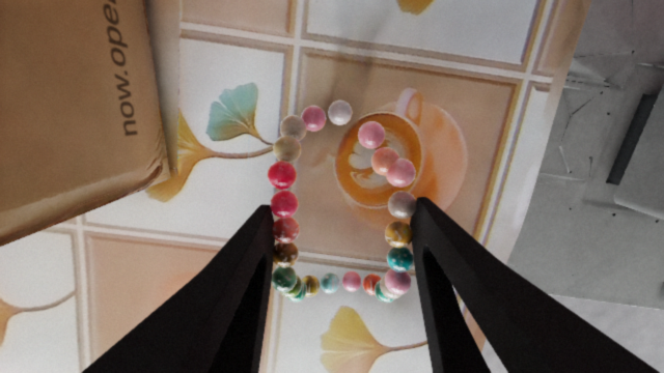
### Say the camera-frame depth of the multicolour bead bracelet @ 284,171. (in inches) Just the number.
3

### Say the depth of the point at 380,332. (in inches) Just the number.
6

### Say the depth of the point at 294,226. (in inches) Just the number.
4

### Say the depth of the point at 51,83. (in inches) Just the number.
3

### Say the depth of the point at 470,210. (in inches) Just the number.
6

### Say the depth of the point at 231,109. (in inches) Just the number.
5

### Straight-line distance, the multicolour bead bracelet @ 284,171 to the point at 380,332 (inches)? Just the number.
5

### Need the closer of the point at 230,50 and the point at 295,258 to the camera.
point at 295,258

